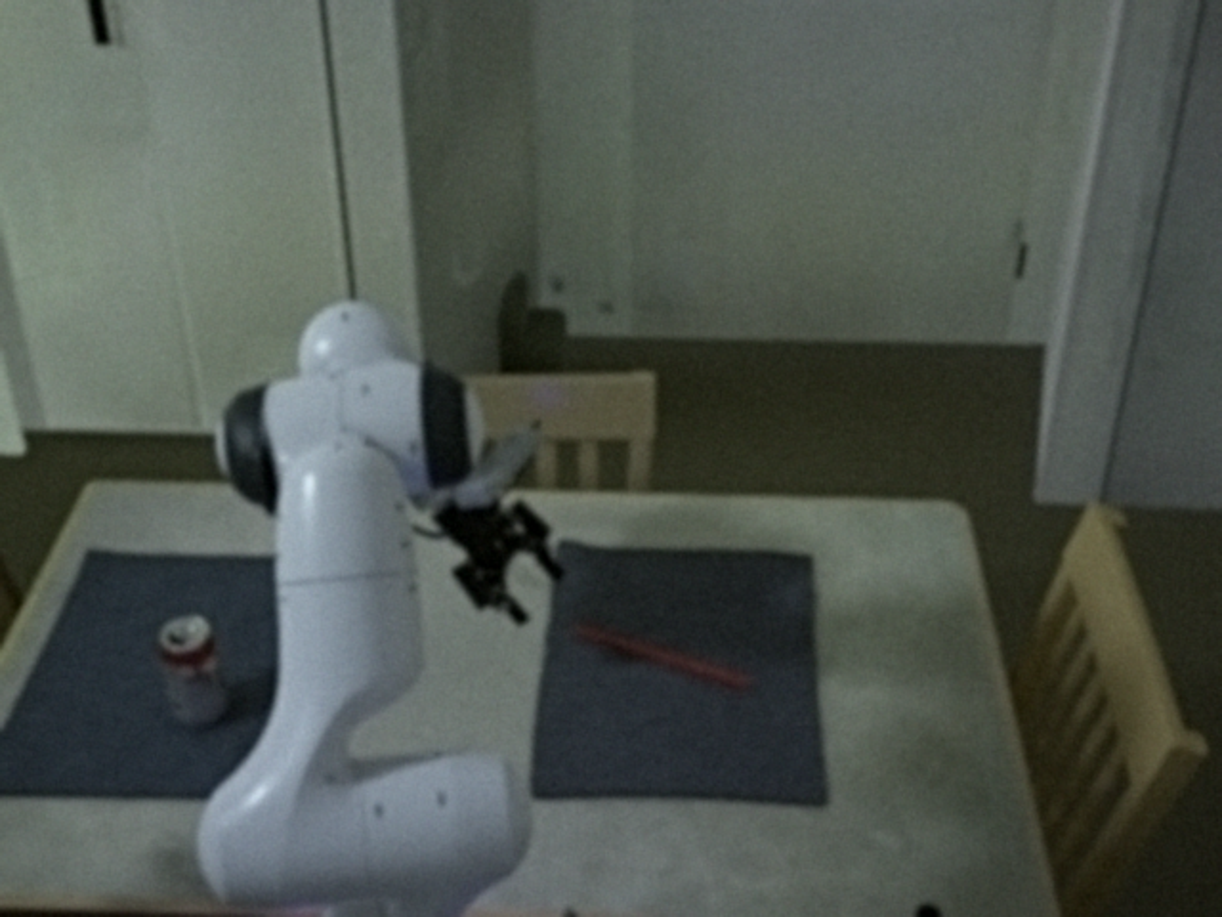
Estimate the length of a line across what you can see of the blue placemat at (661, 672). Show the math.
True size ≈ 32.7 cm
Endpoints: (542, 669), (816, 676)
Size in the image = √((816 - 542)² + (676 - 669)²) = 274 px
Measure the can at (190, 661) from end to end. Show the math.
True size ≈ 12.6 cm
Endpoints: (181, 619), (204, 725)
Size in the image = √((204 - 181)² + (725 - 619)²) = 108 px
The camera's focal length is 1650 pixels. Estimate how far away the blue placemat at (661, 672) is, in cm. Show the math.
Distance from the camera = focal length × true size / size in the image = 1650 × 32.7 / 274 = 196.9 cm
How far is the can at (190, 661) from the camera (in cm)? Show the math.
Distance from the camera = focal length × true size / size in the image = 1650 × 12.6 / 108 = 192.5 cm
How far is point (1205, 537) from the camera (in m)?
3.42
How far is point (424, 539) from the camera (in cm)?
218.8
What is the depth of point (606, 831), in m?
1.76
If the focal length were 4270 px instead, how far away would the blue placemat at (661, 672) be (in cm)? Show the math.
Distance from the camera = focal length × true size / size in the image = 4270 × 32.7 / 274 = 509.6 cm
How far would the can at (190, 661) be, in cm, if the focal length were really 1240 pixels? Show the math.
Distance from the camera = focal length × true size / size in the image = 1240 × 12.6 / 108 = 144.7 cm
